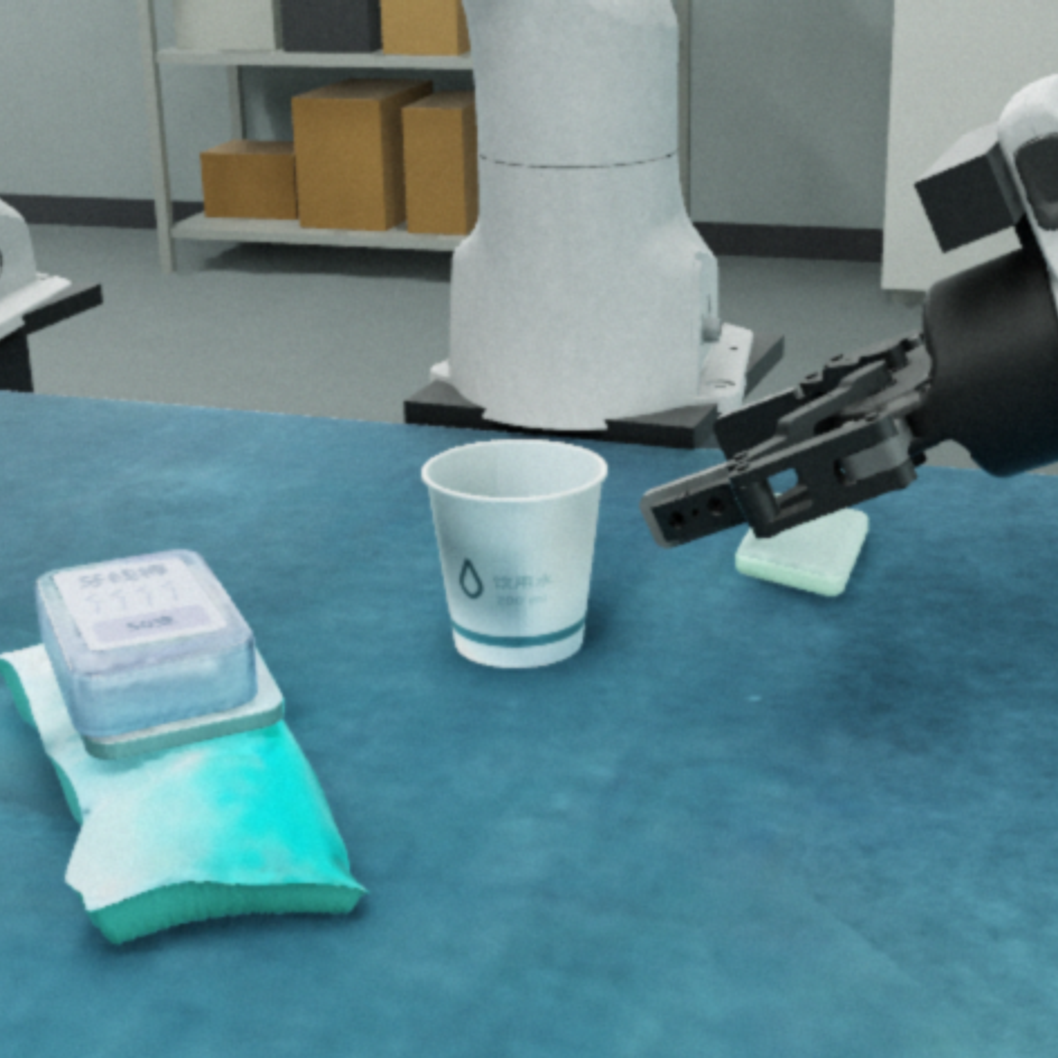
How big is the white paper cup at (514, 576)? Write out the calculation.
Physical span ≈ 9.9 cm
Edge pixels: (514, 439), (514, 667)
Apparent span = 667 − 439 = 228 px
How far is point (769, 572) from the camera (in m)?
0.835
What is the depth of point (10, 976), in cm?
56.3
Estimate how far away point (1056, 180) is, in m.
0.608
